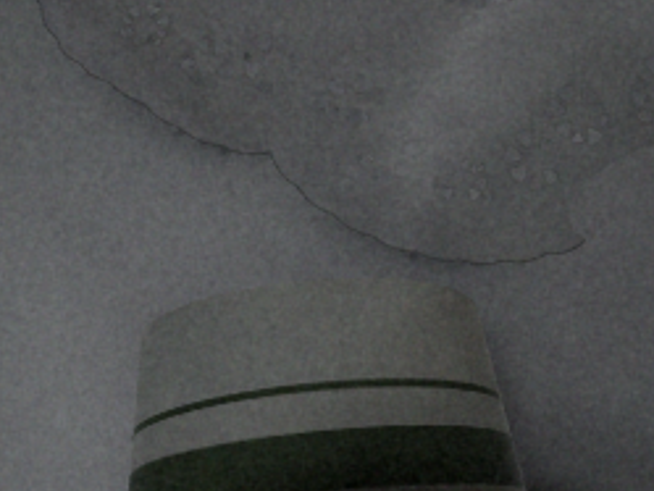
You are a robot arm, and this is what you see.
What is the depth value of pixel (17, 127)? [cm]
around 24.0 cm
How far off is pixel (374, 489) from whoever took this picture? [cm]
around 15.6 cm
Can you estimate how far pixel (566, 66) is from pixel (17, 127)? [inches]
around 5.0 in
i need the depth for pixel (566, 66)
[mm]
around 242 mm
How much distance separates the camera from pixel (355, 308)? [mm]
around 168 mm
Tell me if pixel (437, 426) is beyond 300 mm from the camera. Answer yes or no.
no
